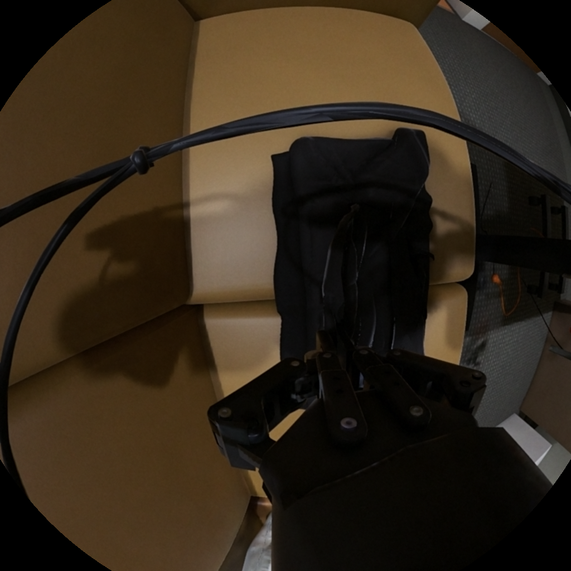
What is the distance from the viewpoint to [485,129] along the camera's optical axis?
2.110ft

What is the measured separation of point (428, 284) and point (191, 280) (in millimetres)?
340

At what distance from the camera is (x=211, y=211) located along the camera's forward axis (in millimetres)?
291

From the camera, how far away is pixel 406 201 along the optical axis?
0.244 meters

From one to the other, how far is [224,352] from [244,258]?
15.4 centimetres

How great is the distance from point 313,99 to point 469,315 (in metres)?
0.883

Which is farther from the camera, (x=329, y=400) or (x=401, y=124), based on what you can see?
(x=401, y=124)

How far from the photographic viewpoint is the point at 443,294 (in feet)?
1.059

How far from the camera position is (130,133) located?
0.170 metres

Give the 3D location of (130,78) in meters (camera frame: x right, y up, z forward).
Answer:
(-0.176, 0.235, 0.141)

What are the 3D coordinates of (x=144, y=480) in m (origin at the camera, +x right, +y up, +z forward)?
(-0.163, -0.224, 0.161)

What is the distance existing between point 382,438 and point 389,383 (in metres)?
0.025

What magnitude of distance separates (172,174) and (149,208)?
0.068 metres

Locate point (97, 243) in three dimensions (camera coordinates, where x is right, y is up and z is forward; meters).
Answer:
(-0.171, 0.038, 0.158)

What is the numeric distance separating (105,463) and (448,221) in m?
0.535

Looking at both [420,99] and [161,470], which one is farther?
[420,99]

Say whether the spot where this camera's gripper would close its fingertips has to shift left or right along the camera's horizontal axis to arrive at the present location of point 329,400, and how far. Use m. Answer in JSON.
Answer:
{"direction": "left", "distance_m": 0.017}

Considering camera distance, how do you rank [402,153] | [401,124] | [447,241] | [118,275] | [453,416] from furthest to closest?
[447,241], [401,124], [402,153], [118,275], [453,416]

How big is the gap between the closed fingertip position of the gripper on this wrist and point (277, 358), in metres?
0.190

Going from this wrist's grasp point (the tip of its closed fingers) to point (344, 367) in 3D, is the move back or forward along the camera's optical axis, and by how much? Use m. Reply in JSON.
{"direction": "back", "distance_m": 0.032}

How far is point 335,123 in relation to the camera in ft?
0.842

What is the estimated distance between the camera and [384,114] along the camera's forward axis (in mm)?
62

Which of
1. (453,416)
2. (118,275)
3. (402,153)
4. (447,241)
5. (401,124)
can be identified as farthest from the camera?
(447,241)

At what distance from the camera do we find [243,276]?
30.9cm

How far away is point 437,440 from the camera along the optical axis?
0.105 feet

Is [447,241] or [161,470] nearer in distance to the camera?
[161,470]

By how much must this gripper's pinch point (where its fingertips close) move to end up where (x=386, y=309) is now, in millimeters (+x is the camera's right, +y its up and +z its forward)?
(89, 13, 92)
